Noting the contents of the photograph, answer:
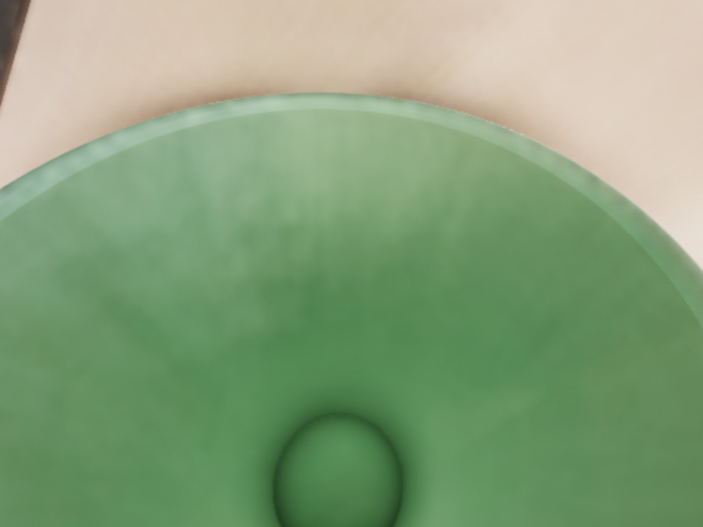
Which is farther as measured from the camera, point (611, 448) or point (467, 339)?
point (467, 339)

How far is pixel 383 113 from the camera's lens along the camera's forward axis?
6.2 cm

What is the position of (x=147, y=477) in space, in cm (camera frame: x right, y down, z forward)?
(-3.9, 4.1, 6.5)

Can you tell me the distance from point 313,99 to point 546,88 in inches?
1.63

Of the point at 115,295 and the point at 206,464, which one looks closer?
the point at 115,295

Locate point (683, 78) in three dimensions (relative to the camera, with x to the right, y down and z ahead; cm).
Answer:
(5.8, -3.2, 6.1)

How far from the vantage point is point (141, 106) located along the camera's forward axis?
0.217 ft

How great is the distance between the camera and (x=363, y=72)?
0.062 meters

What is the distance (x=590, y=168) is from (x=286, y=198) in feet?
0.210

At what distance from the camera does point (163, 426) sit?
2.89 inches

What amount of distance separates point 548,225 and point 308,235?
0.050 metres

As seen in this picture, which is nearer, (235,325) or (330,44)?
(330,44)

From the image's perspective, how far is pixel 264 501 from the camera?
0.388 ft

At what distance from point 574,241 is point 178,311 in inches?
2.91

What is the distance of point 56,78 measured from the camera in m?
0.063

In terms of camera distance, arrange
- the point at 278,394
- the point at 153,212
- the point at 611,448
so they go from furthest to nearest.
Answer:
the point at 278,394, the point at 153,212, the point at 611,448

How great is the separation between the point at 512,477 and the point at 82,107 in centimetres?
10.4

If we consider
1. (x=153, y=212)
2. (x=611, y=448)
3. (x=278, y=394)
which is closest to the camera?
(x=611, y=448)

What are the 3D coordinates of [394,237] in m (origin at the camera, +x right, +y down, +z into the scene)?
(0.010, -0.006, 0.080)

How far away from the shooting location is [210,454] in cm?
9.1

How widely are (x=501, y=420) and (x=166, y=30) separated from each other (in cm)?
9.3

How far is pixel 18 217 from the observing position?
4.6cm

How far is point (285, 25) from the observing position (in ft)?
0.188
